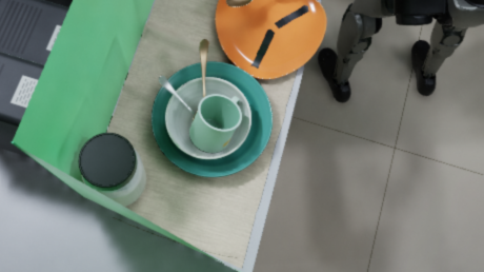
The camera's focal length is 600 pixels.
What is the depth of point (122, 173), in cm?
105.6
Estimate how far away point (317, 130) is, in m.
2.053
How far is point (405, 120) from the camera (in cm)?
207.4
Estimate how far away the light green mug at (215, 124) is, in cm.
117.0
